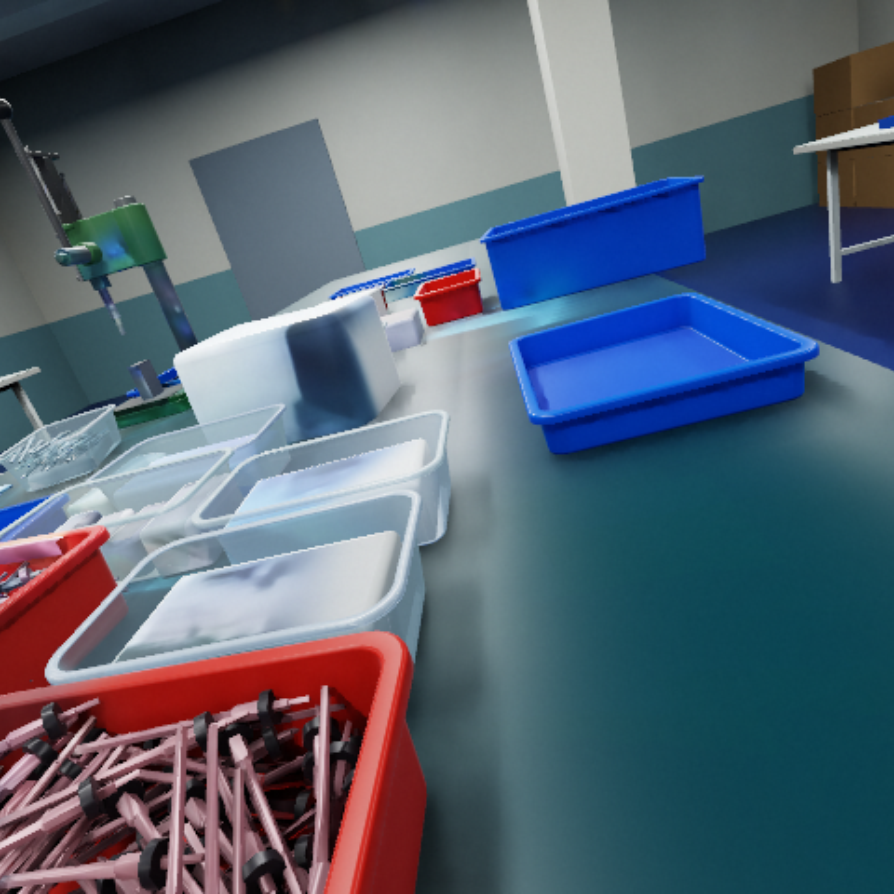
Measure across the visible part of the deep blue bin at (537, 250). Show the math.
Real size ≈ 37.8 cm
Edge pixels: (491, 271), (701, 215)
Size in pixels = √((701 - 491)² + (271 - 215)²) = 217 px
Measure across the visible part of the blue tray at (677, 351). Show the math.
Real size ≈ 22.6 cm
Edge pixels: (523, 398), (793, 333)
Size in pixels = √((793 - 523)² + (398 - 333)²) = 278 px
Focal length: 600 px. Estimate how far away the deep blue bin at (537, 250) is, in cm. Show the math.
Distance = focal length · real size / size in pixels = 600 · 37.8 / 217 = 104.5 cm
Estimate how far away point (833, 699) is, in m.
0.232
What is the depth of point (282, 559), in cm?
36.8
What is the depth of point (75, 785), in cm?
22.6
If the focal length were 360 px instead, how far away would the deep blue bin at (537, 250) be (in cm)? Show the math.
Distance = focal length · real size / size in pixels = 360 · 37.8 / 217 = 62.7 cm
